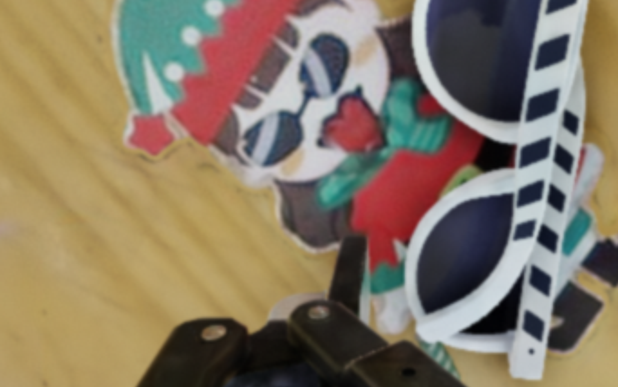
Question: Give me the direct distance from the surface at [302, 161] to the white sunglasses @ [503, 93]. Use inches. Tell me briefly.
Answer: Somewhere around 2.4 in.

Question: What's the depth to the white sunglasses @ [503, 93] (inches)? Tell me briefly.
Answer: Approximately 6.1 in.

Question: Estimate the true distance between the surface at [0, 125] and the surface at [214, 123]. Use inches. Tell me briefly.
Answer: About 2.3 in apart.

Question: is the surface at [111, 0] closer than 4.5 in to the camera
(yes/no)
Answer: No.

